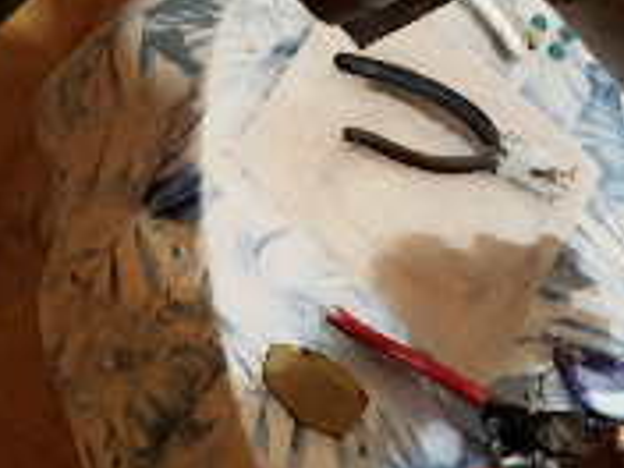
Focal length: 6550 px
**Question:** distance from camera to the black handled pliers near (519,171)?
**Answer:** It's roughly 14.9 ft from the lens.

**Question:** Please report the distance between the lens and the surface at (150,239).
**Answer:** 14.2 ft or so.

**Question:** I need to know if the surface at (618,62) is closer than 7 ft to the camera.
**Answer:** Nope.

